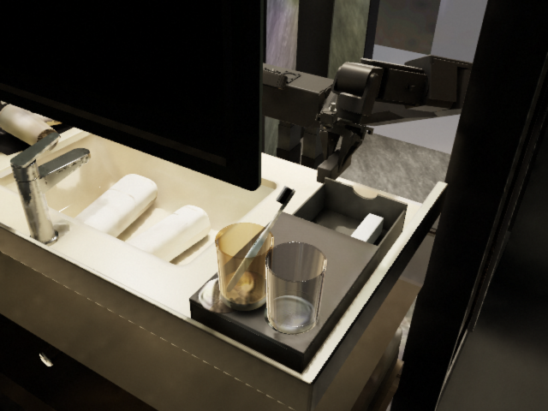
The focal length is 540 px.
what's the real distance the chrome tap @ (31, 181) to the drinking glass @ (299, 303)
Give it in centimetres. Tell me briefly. About 51.7 cm.
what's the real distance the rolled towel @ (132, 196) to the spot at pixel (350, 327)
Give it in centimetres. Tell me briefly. About 68.9 cm.
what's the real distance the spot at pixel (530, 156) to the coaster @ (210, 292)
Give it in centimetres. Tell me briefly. About 117.1 cm.
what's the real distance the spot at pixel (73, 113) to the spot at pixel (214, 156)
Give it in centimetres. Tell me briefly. About 20.2 cm.
